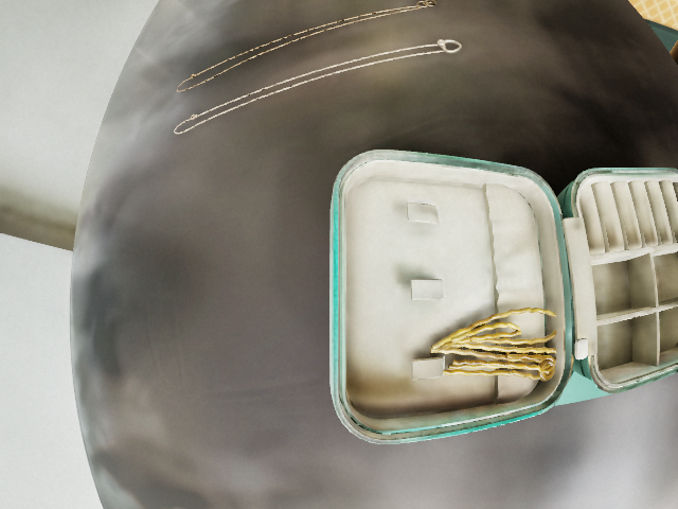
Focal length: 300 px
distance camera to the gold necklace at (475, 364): 4 inches
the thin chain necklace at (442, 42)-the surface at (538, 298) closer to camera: the surface at (538, 298)
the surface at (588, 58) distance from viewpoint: 5 inches
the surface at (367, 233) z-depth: 4 inches
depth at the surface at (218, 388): 6 inches
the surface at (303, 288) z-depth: 6 inches
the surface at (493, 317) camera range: 4 inches
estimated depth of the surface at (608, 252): 4 inches
